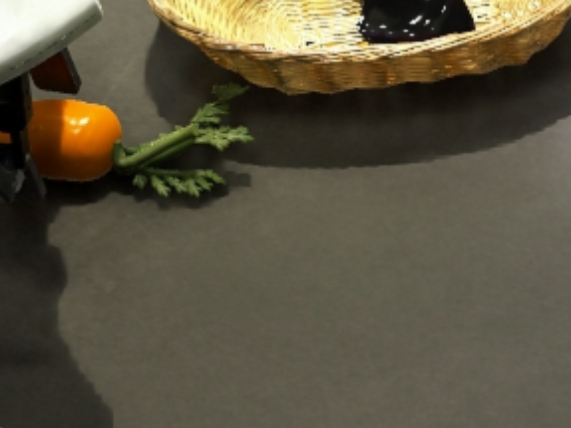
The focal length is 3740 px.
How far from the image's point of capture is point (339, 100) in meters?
1.791

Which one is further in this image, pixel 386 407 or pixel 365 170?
pixel 365 170

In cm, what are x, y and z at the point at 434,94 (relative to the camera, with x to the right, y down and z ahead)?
(7.1, -5.7, 178.8)

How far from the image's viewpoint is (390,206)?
173.7cm

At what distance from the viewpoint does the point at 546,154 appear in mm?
1751

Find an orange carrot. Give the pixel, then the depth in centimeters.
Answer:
(88, 154), 174.4 centimeters

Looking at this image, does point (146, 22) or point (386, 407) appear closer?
point (386, 407)

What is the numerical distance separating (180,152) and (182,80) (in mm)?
68

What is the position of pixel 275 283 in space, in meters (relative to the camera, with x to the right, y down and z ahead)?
(-0.005, 0.032, 1.708)

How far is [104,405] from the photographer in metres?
1.665

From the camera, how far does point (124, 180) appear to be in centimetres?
176.7

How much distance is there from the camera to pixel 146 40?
72.25 inches

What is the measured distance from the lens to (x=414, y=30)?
180.5 cm

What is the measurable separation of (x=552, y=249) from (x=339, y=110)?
0.464 ft

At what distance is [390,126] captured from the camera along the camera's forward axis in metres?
1.775

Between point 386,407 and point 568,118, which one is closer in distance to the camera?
point 386,407

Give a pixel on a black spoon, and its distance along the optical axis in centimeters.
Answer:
[418, 2], 181.1 centimeters

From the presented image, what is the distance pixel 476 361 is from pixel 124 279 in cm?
17.3

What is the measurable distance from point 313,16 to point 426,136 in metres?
0.097
